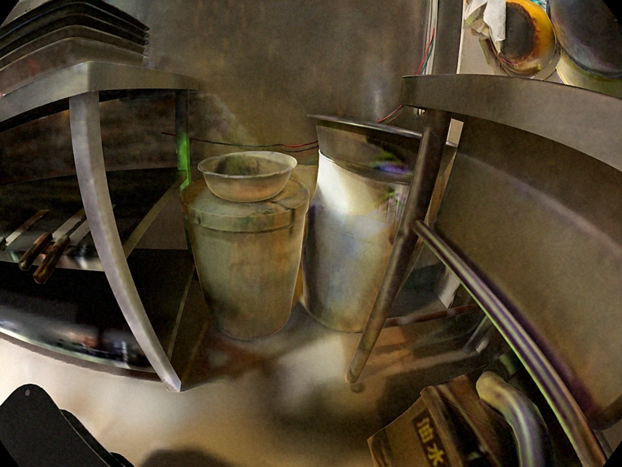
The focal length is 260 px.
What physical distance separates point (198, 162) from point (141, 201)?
1.264 feet

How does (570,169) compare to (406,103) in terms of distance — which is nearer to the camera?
(570,169)

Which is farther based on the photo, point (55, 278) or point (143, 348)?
point (55, 278)

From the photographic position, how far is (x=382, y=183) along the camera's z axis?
0.603 metres

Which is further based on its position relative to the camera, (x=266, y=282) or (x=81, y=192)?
(x=266, y=282)

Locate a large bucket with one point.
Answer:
(245, 259)

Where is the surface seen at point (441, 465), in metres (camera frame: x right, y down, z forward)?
(0.226, 0.402, 0.274)

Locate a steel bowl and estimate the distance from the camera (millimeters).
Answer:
(389,161), 540 millimeters

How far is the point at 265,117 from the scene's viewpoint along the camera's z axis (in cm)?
85.1

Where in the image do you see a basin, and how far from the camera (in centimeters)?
(256,171), 77.9 centimeters

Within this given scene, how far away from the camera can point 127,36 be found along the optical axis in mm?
288

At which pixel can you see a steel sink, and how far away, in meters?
[533, 211], 0.203 meters

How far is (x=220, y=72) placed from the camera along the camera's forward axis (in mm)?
740

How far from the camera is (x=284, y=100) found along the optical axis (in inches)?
32.71

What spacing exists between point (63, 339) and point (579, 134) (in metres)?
1.092

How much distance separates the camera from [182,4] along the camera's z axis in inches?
22.63

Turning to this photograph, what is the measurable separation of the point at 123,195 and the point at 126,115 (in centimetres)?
42.7

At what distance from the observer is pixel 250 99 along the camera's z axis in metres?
0.809

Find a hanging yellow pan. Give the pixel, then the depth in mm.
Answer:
[528,40], 411 mm

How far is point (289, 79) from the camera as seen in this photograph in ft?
2.607

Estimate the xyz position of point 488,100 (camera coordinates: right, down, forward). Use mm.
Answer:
(174, -131, 187)

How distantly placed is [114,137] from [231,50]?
22.05 inches
